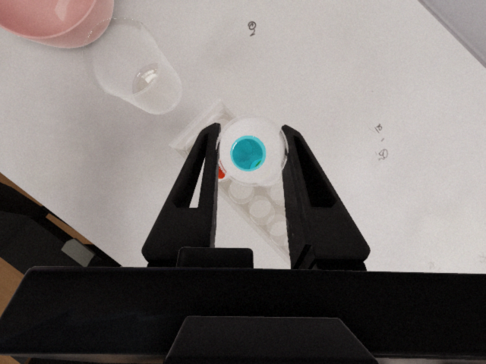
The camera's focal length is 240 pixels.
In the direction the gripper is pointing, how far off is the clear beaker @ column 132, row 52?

Approx. 8.6 in

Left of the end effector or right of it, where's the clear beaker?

Left

